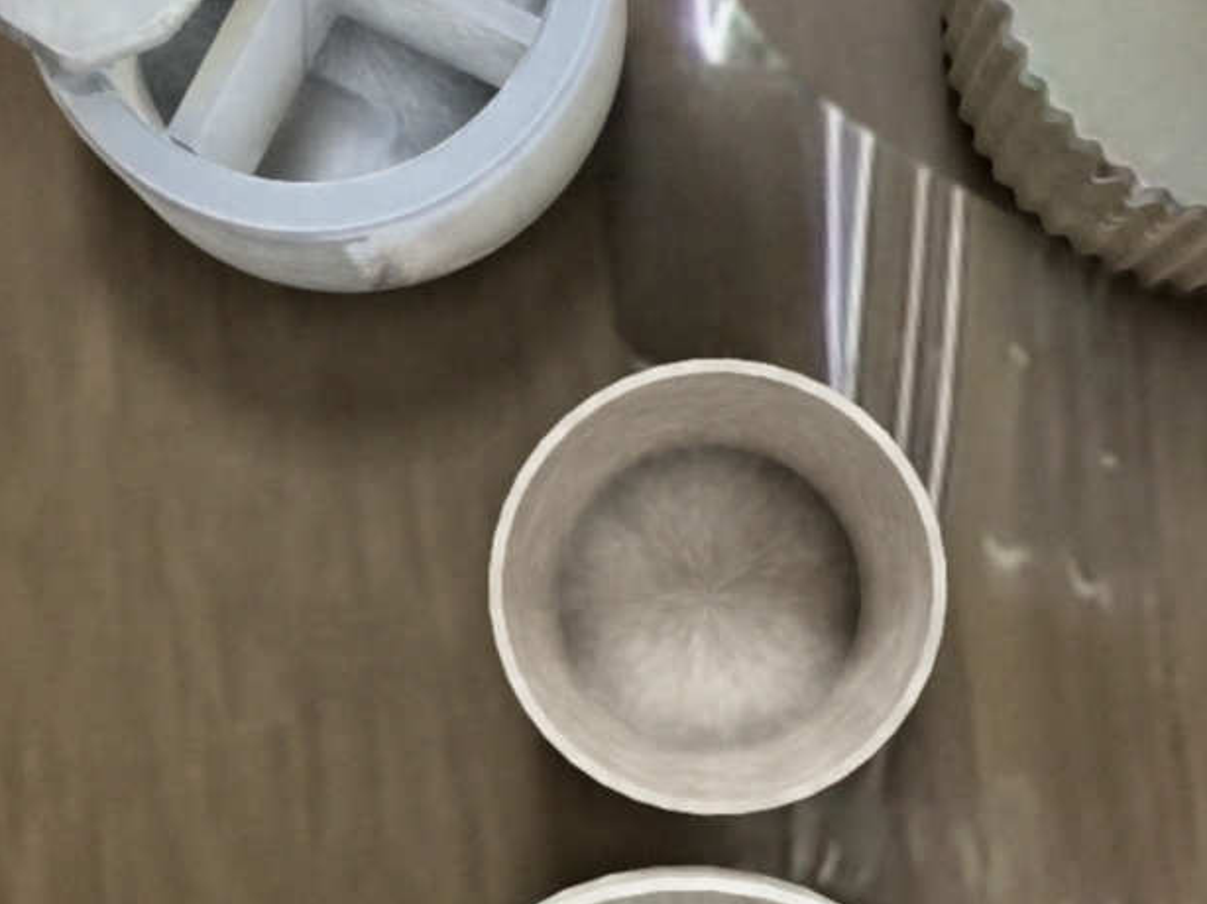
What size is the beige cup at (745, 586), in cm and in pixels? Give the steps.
Physical size ≈ 5.6 cm
Edge pixels: (489, 586), (945, 586)
Size in pixels = 945 - 489 = 456 px
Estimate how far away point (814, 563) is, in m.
0.325
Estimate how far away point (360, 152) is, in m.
0.331
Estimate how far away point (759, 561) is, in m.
0.326
